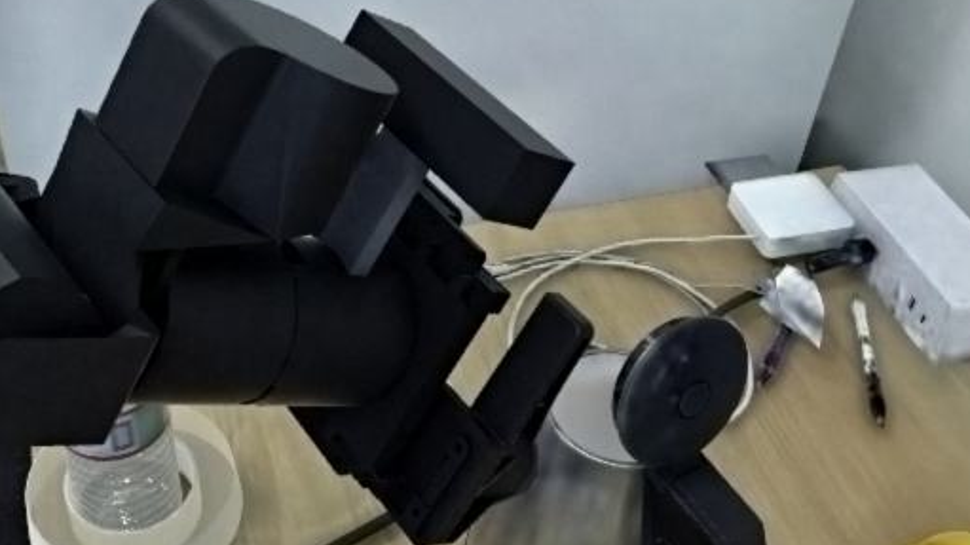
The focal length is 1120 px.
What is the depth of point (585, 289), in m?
0.908
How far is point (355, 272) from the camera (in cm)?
36.7
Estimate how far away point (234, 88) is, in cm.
28.5
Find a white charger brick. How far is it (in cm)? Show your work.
Position in the image: (800, 204)
Endpoints: (738, 222), (842, 207)
Size in the image = sqrt((842 - 738)**2 + (222 - 207)**2) = 105 px
Actual size ~ 8.8 cm
Distance from the camera = focal length * actual size / size in the image = 1120 * 8.8 / 105 = 93.9 cm
